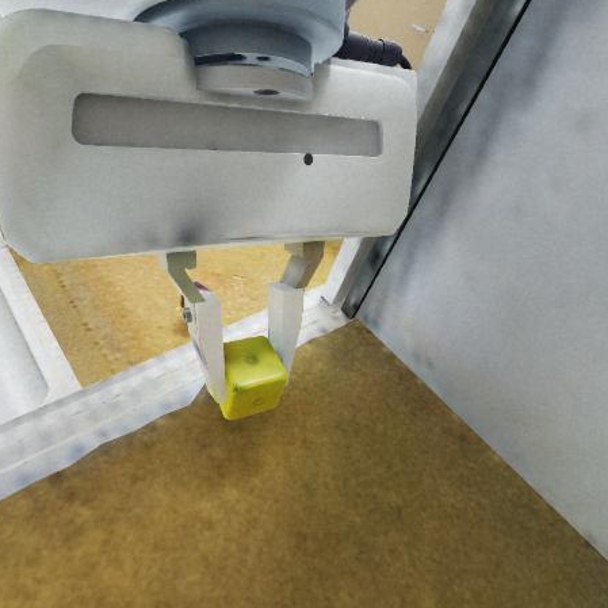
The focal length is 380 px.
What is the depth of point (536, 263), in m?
0.22
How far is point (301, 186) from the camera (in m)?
0.18
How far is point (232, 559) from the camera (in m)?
0.21
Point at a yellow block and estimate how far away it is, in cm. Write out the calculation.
Position in the image: (253, 356)
Opposite edges: (243, 338), (258, 412)
Span in pixels = sqrt((258 - 243)**2 + (412 - 338)**2) = 76 px
Physical span ~ 4.7 cm
Distance from the camera = focal length * physical span / span in pixels = 380 * 4.7 / 76 = 23.5 cm
